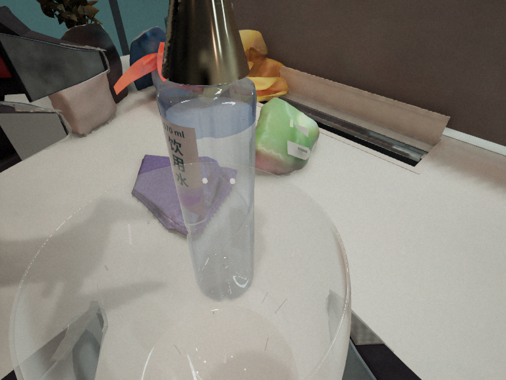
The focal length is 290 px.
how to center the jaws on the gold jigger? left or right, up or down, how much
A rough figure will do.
Left by 0 inches, then up by 3 inches.
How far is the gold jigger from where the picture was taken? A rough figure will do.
Around 6 inches.
